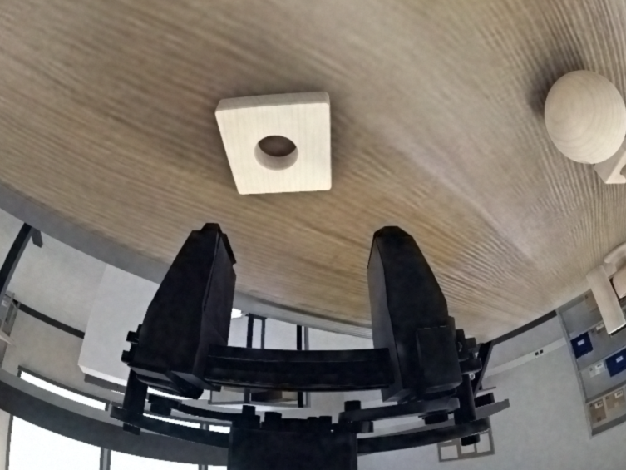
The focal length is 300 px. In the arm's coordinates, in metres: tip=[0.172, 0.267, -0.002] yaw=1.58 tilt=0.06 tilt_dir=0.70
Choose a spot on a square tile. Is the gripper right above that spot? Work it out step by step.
Square tile: pixel (258, 117)
Where the gripper would land: (300, 173)
Error right in the image ~ -0.015 m
Error up in the image ~ 0.028 m
Image right, in the arm's axes = (cos(yaw), sin(yaw)) = (cos(1.58), sin(1.58)) = (-0.009, 1.000)
Image up, in the arm's axes = (-sin(yaw), cos(yaw)) = (-1.000, -0.009)
Move = error right * image right + error up * image up = -0.015 * (-0.009, 1.000) + 0.028 * (-1.000, -0.009) = (-0.028, -0.015) m
Goal = tip + move = (0.172, 0.267) + (-0.028, -0.015) = (0.144, 0.252) m
Length of the move = sqrt((-0.028)**2 + (-0.015)**2) = 0.032 m
Lined up (within 0.02 m)? 0.032 >= 0.02, so no
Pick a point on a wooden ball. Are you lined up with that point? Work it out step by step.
Wooden ball: pixel (584, 137)
Where the gripper would land: (300, 173)
Error right in the image ~ 0.108 m
Error up in the image ~ 0.041 m
Image right, in the arm's axes = (cos(yaw), sin(yaw)) = (cos(1.58), sin(1.58)) = (-0.009, 1.000)
Image up, in the arm's axes = (-sin(yaw), cos(yaw)) = (-1.000, -0.009)
Move = error right * image right + error up * image up = 0.108 * (-0.009, 1.000) + 0.041 * (-1.000, -0.009) = (-0.042, 0.108) m
Goal = tip + move = (0.172, 0.267) + (-0.042, 0.108) = (0.130, 0.375) m
Length of the move = sqrt((-0.042)**2 + 0.108**2) = 0.116 m
Lined up (within 0.02 m)? 0.116 >= 0.02, so no
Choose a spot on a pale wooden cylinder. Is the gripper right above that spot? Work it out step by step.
Pale wooden cylinder: pixel (603, 283)
Where the gripper would land: (300, 173)
Error right in the image ~ 0.373 m
Error up in the image ~ -0.172 m
Image right, in the arm's axes = (cos(yaw), sin(yaw)) = (cos(1.58), sin(1.58)) = (-0.009, 1.000)
Image up, in the arm's axes = (-sin(yaw), cos(yaw)) = (-1.000, -0.009)
Move = error right * image right + error up * image up = 0.373 * (-0.009, 1.000) + (-0.172) * (-1.000, -0.009) = (0.169, 0.375) m
Goal = tip + move = (0.172, 0.267) + (0.169, 0.375) = (0.341, 0.642) m
Length of the move = sqrt(0.169**2 + 0.375**2) = 0.411 m
Lined up (within 0.02 m)? 0.411 >= 0.02, so no
